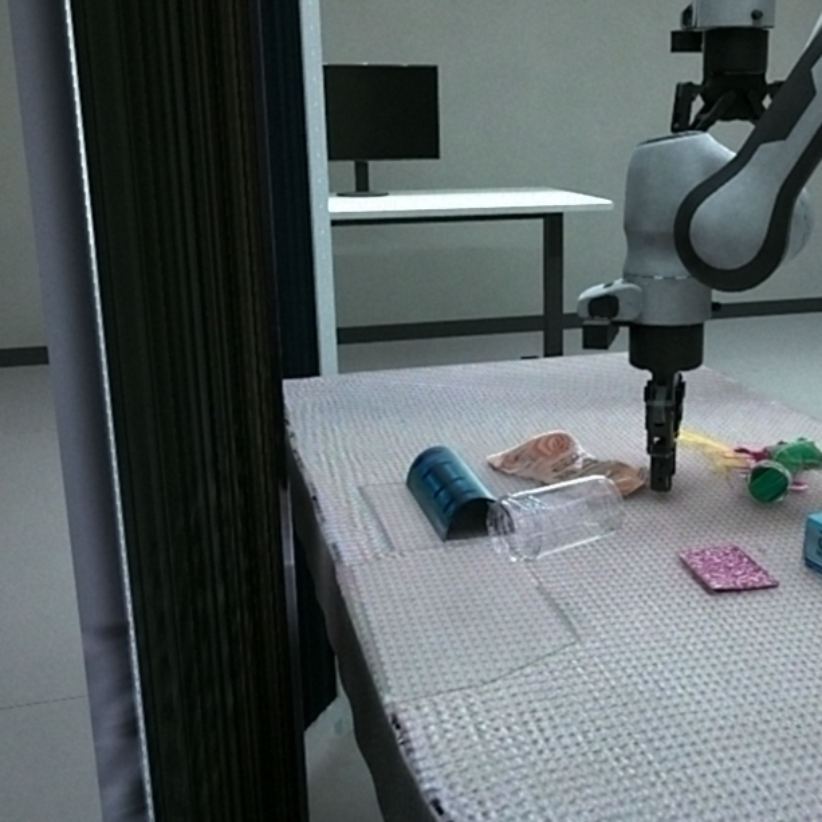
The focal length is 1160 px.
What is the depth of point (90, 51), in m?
0.524
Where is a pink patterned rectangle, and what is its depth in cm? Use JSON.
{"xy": [731, 567], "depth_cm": 98.4}
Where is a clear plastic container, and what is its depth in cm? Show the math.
Location: (534, 530)
Edge pixels: (489, 534), (624, 505)
Size in the image = sqrt((624 - 489)**2 + (534 - 505)**2) = 138 px
Actual size ~ 12.4 cm
Distance = focal length * actual size / size in the image = 1160 * 12.4 / 138 = 104.2 cm
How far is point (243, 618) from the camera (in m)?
0.849
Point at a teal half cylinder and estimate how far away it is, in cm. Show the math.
Location: (437, 498)
Edge pixels: (419, 508), (470, 467)
Size in the image = sqrt((470 - 419)**2 + (508 - 467)**2) = 65 px
Actual size ~ 6.3 cm
Distance = focal length * actual size / size in the image = 1160 * 6.3 / 65 = 112.4 cm
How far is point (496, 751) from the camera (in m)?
0.718
